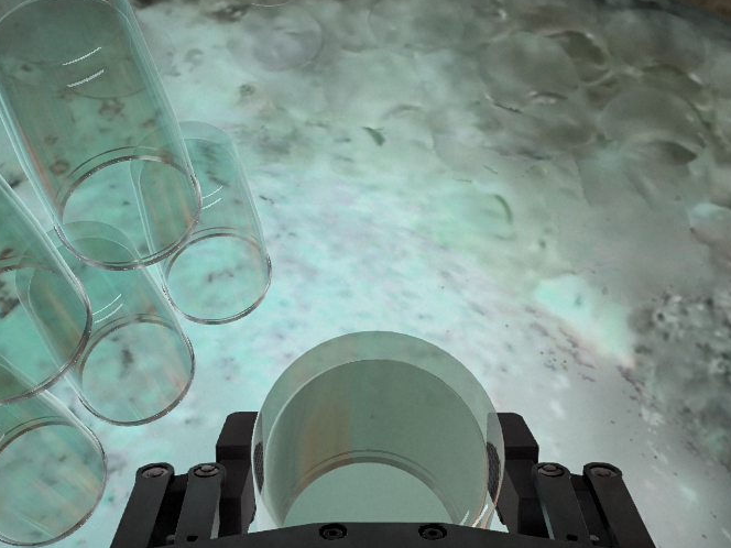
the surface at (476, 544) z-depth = 11.6 centimetres
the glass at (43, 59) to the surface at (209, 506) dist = 15.8 centimetres
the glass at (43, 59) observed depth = 22.3 centimetres
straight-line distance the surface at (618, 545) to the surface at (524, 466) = 3.4 centimetres
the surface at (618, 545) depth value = 12.2 centimetres
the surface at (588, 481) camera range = 14.5 centimetres
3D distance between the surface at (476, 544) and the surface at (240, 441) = 6.1 centimetres
